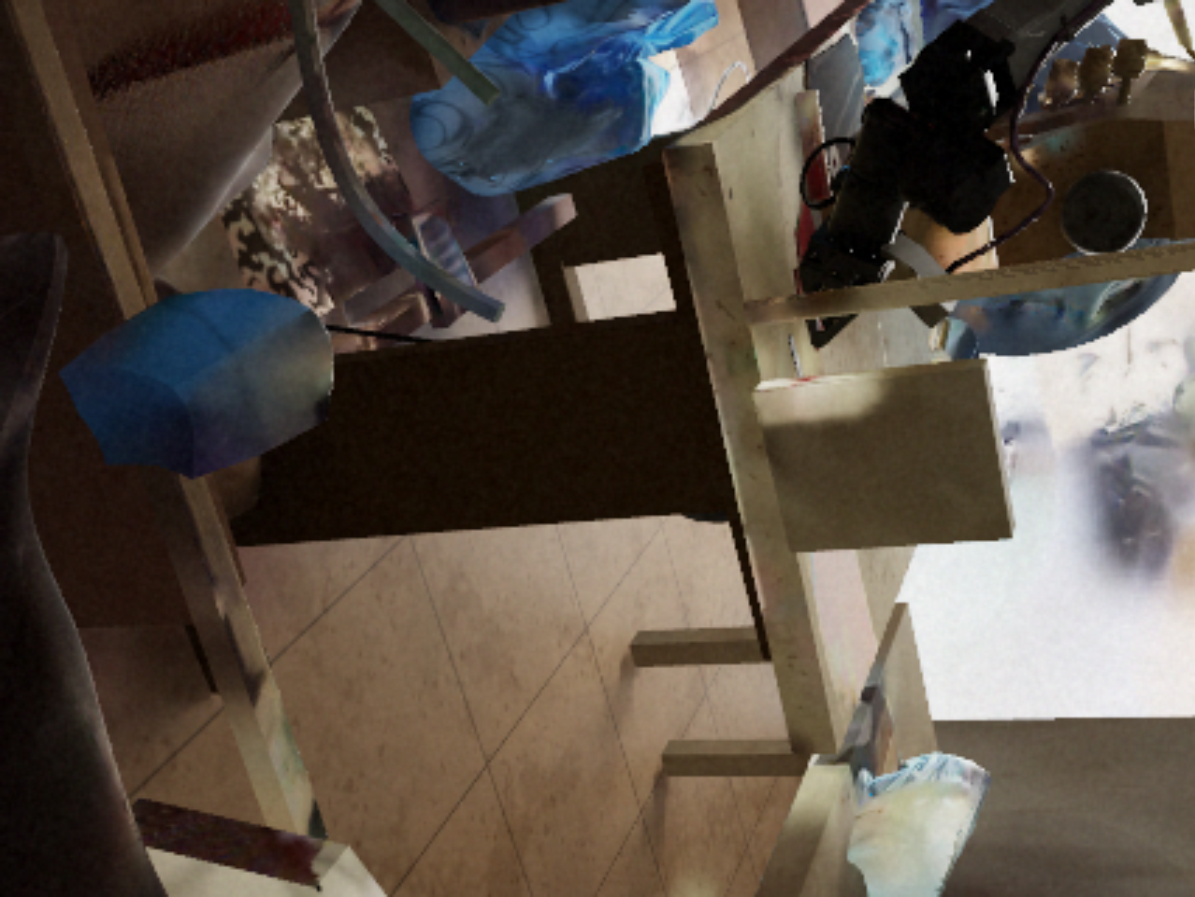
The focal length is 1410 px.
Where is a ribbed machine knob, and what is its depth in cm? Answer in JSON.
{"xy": [1070, 71], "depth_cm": 131.4}
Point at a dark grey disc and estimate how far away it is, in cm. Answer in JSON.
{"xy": [1098, 220], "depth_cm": 128.6}
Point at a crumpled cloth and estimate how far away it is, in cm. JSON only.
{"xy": [932, 833], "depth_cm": 203.6}
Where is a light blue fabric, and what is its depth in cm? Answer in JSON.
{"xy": [876, 46], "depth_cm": 159.7}
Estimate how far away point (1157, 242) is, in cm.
179.9
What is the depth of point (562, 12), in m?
1.989
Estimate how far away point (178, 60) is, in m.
1.054
